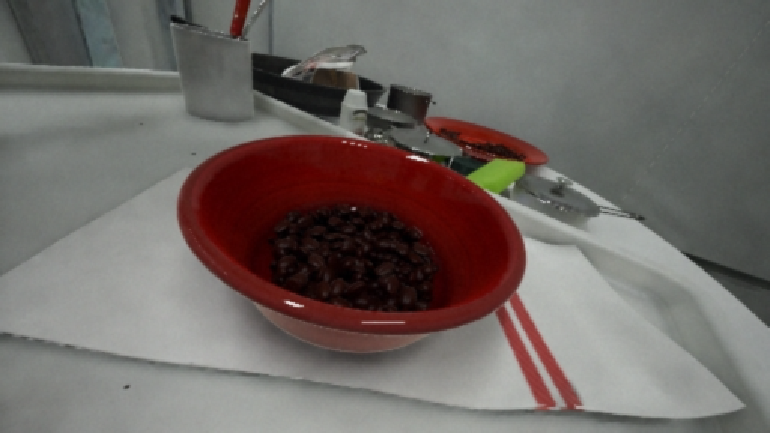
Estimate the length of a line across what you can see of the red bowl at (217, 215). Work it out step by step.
True size ≈ 12.9 cm
Edge pixels: (177, 202), (518, 287)
Size in the image = sqrt((518 - 177)^2 + (287 - 202)^2) = 351 px
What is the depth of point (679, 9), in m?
0.552
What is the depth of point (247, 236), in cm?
14.7
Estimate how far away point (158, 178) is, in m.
0.208
